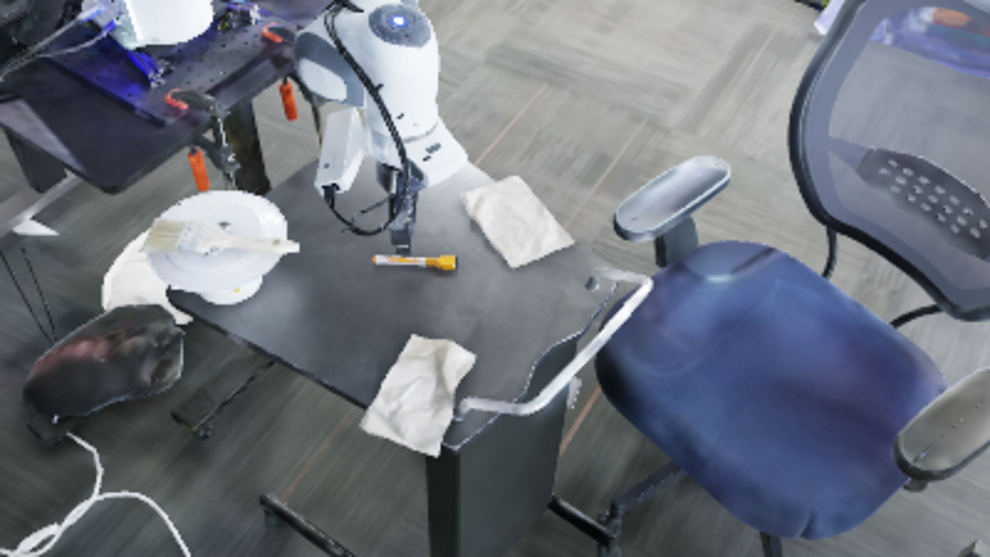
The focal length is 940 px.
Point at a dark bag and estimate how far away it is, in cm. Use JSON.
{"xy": [77, 375], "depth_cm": 198.8}
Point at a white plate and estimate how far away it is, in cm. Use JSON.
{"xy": [189, 271], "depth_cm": 122.7}
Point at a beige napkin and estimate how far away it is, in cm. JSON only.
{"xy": [409, 419], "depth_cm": 118.0}
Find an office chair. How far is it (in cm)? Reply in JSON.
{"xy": [763, 352], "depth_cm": 154.1}
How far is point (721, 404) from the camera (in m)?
1.486
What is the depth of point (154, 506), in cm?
189.2
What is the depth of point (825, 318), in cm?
158.8
